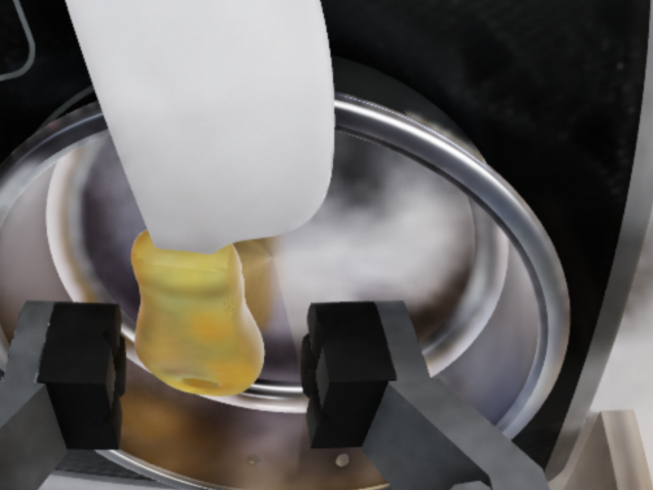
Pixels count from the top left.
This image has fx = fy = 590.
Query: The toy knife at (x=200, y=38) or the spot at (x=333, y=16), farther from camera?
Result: the spot at (x=333, y=16)
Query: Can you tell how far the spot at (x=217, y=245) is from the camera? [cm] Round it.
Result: 8 cm
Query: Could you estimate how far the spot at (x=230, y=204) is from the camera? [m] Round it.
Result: 0.07 m
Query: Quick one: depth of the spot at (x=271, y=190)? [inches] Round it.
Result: 3 in
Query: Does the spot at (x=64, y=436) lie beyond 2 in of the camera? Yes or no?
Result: yes
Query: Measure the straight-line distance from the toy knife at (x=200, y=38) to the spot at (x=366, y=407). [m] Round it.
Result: 0.06 m
